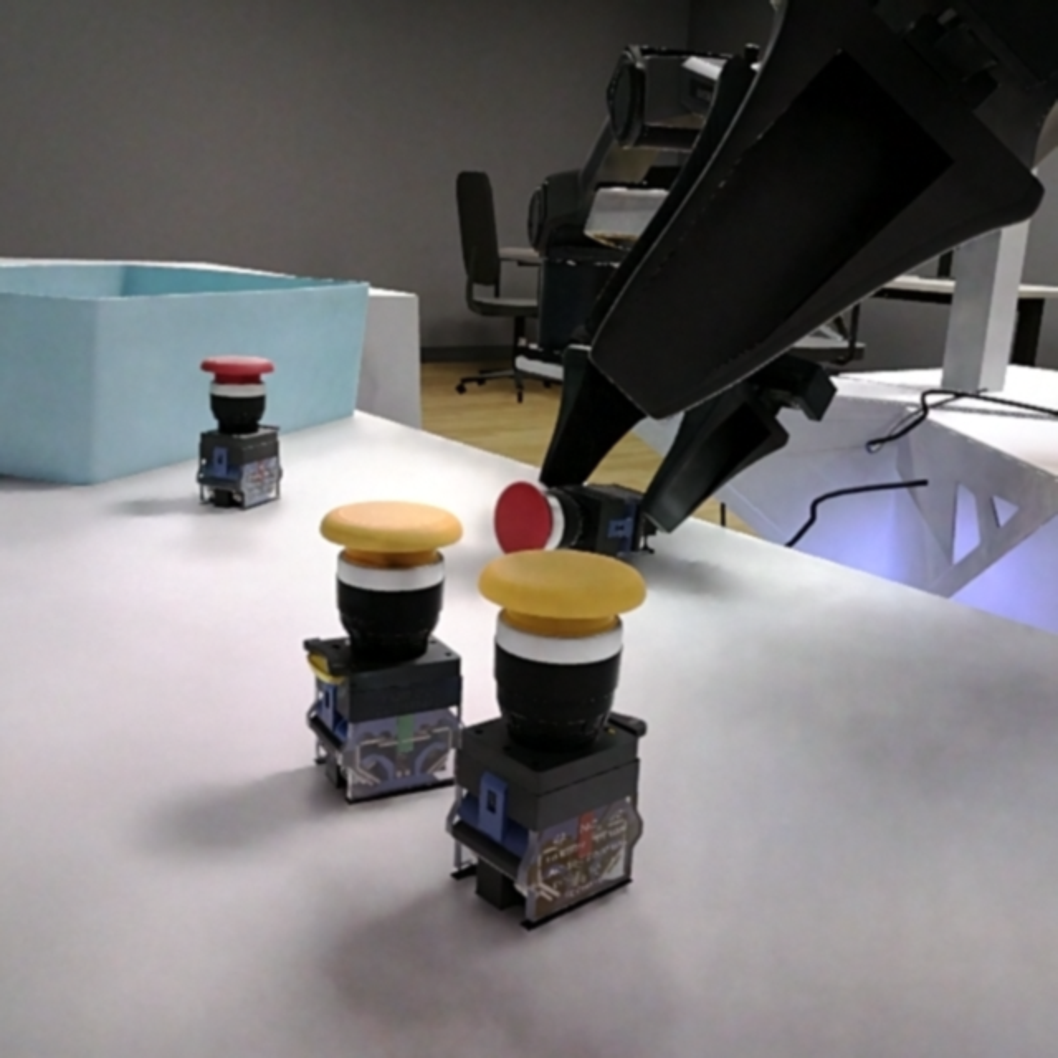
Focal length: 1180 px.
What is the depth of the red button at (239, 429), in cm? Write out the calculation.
Actual span ≈ 8.1 cm
Endpoints: (239, 357), (239, 510)
Apparent span = 510 - 357 = 153 px
Distance from the camera = focal length · actual span / apparent span = 1180 · 8.1 / 153 = 62.5 cm
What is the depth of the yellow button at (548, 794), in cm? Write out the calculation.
Actual span ≈ 8.5 cm
Endpoints: (530, 930), (581, 552)
Apparent span = √((581 - 530)² + (930 - 552)²) = 381 px
Distance from the camera = focal length · actual span / apparent span = 1180 · 8.5 / 381 = 26.3 cm
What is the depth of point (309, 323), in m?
0.828
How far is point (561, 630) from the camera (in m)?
0.257
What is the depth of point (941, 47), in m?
0.183
